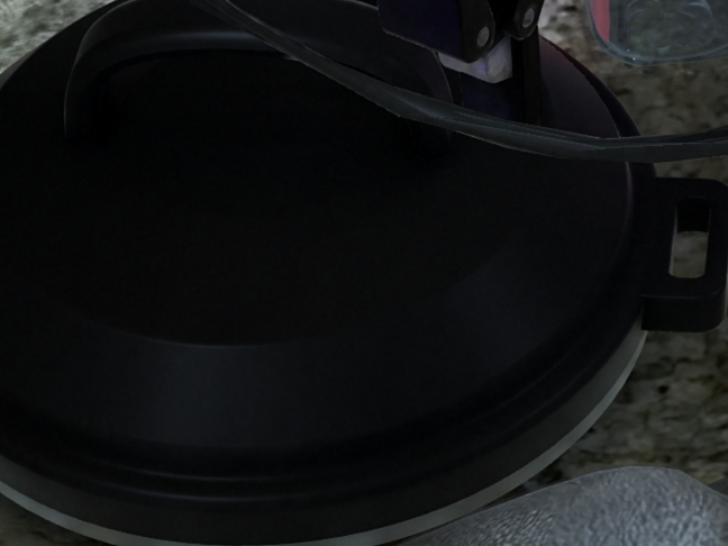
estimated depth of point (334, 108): 110.5 cm
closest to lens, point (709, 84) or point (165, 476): point (165, 476)
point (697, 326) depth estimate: 109.9 cm
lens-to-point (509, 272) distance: 106.3 cm
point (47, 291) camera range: 106.4 cm
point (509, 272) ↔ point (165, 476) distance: 13.3 cm
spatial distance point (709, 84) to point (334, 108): 19.7 cm
